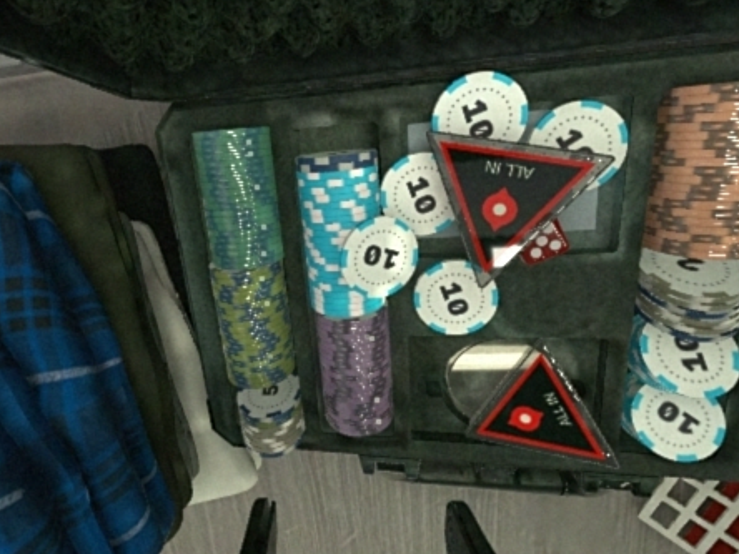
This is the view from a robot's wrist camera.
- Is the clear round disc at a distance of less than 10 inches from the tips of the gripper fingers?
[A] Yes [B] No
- [A] Yes
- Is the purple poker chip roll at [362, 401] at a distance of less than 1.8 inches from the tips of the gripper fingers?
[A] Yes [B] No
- [B] No
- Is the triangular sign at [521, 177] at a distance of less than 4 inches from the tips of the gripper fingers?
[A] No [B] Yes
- [A] No
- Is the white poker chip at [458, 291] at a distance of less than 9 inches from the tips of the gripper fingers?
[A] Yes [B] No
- [A] Yes
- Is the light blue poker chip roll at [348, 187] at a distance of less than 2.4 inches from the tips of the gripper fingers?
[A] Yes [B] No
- [B] No
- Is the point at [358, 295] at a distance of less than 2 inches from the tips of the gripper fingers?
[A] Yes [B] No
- [B] No
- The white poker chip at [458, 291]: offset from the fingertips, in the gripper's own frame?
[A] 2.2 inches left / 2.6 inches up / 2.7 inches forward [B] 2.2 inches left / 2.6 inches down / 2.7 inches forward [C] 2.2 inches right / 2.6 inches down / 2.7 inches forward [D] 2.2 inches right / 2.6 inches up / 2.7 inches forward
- [D] 2.2 inches right / 2.6 inches up / 2.7 inches forward
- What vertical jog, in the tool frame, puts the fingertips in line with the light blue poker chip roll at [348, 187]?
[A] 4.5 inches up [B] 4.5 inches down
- [A] 4.5 inches up
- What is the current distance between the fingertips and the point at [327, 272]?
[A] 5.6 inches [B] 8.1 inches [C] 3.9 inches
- [C] 3.9 inches
